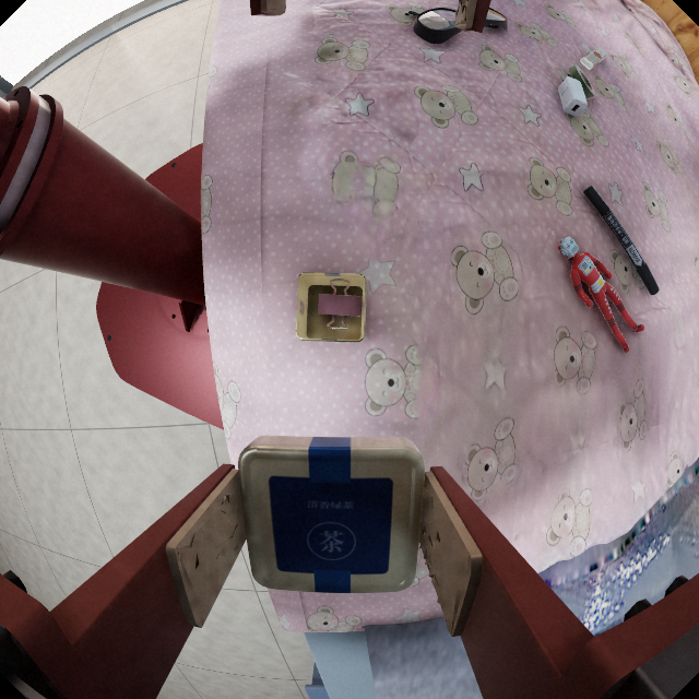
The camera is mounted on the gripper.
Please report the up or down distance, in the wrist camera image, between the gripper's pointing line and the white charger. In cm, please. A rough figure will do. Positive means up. 32
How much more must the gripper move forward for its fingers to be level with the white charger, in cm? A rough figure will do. 15
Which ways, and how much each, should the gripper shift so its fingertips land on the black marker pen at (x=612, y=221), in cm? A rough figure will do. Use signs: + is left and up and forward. -28, 17, 17
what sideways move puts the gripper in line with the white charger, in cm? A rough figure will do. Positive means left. -26
